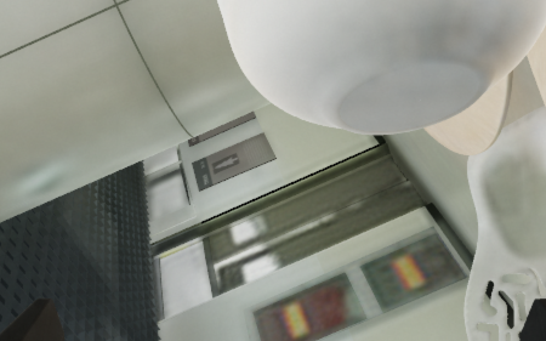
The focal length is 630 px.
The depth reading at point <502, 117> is 85 cm.
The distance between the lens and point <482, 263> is 165 cm.
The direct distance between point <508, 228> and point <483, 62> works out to 161 cm.
